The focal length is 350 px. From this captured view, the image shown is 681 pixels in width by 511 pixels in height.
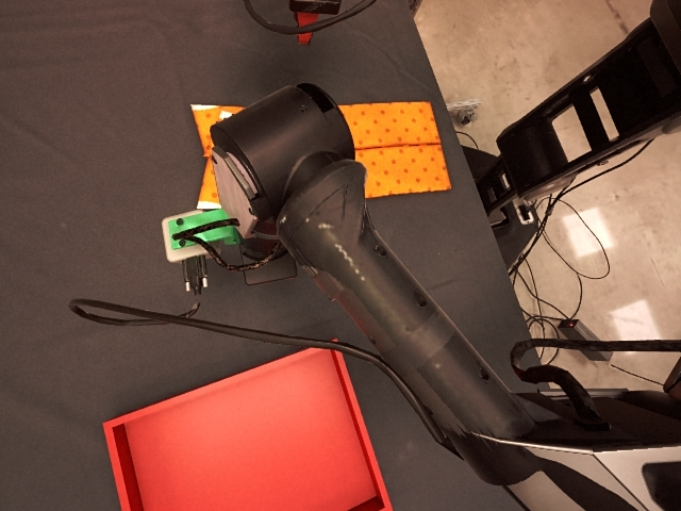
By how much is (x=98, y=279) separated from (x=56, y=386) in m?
0.136

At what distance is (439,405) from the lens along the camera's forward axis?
0.534ft

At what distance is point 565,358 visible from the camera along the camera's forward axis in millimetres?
1601

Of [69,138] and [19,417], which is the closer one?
[19,417]

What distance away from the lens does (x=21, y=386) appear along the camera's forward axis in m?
0.423

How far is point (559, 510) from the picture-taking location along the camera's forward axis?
15.0 cm

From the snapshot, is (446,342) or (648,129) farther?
(648,129)

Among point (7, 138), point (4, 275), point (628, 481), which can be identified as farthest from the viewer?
point (7, 138)

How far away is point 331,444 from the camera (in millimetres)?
479

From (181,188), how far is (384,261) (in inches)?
17.33

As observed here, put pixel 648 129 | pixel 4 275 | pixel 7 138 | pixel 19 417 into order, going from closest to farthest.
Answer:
1. pixel 19 417
2. pixel 4 275
3. pixel 7 138
4. pixel 648 129

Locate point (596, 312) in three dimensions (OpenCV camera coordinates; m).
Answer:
(1.229, 0.273, 1.691)

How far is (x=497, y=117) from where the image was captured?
1.821 m

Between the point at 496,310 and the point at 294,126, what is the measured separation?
516 millimetres

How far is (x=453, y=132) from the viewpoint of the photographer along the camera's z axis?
64.2cm

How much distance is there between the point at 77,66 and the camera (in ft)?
1.708

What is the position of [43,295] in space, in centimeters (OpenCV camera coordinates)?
(-37.9, 5.1, 44.8)

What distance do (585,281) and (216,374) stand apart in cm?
184.5

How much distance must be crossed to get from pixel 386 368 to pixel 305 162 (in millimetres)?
112

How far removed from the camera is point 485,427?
155 mm

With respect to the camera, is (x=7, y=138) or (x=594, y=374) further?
(x=594, y=374)

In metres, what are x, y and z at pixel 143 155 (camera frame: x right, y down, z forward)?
(-0.288, -0.145, 0.513)

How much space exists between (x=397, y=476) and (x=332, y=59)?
674mm
